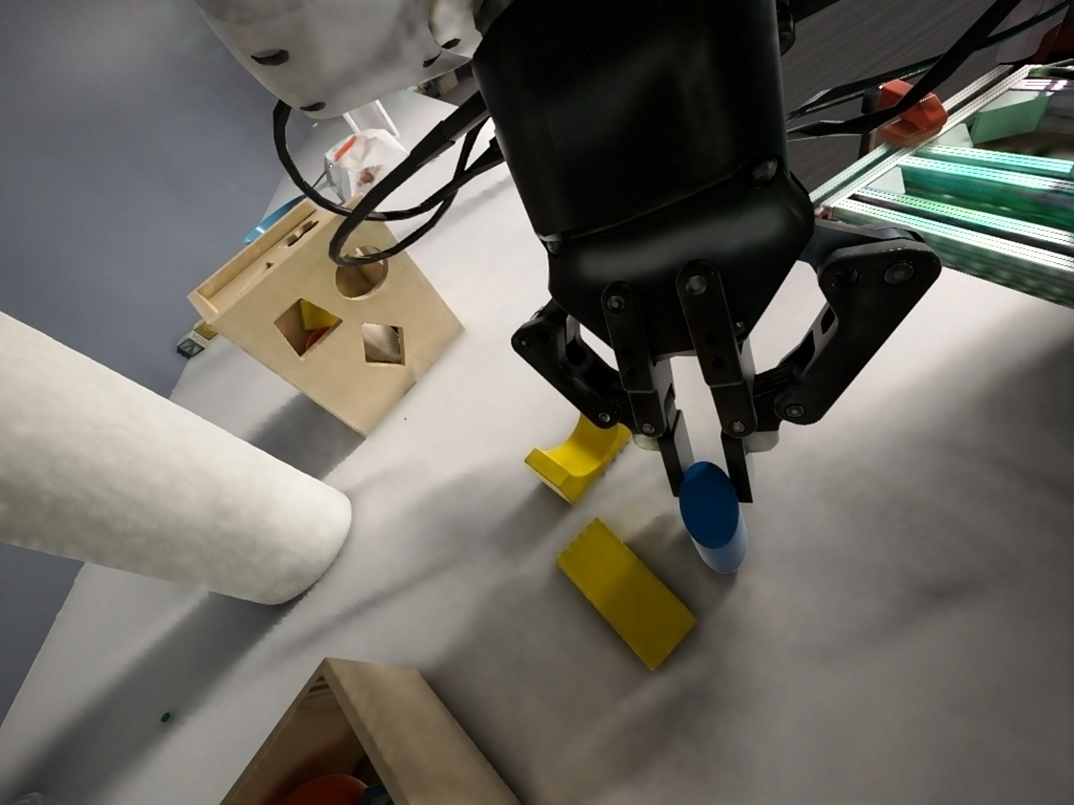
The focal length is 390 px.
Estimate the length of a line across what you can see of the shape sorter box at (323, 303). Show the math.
Physical size ≈ 19.7 cm
Edges: (254, 240), (413, 385)
Size in the image = √((413 - 254)² + (385 - 240)²) = 215 px
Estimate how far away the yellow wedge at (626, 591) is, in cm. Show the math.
Physical size ≈ 2.9 cm
Edges: (602, 615), (649, 570)
Size in the image = √((649 - 602)² + (615 - 570)²) = 65 px
Distance = focal length × physical size / size in the image = 390 × 2.9 / 65 = 17.4 cm
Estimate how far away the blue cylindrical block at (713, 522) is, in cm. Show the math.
Physical size ≈ 4.8 cm
Edges: (696, 462), (728, 573)
Size in the image = √((728 - 696)² + (573 - 462)²) = 116 px
Distance = focal length × physical size / size in the image = 390 × 4.8 / 116 = 16.1 cm
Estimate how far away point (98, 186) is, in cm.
77.7
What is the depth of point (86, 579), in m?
0.41
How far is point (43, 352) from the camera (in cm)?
17.4
